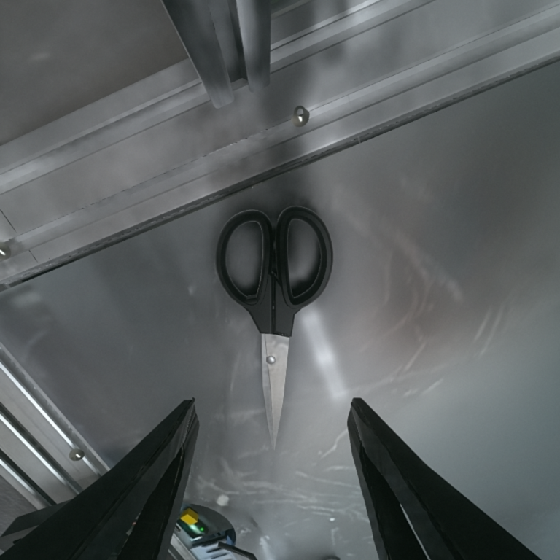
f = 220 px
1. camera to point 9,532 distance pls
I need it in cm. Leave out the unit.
16.0
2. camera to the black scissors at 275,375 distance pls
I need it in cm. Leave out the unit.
15.1
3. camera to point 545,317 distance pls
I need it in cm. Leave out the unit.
15.7
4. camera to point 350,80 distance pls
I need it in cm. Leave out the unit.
11.0
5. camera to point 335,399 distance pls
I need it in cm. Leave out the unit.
16.9
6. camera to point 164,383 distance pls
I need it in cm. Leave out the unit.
15.8
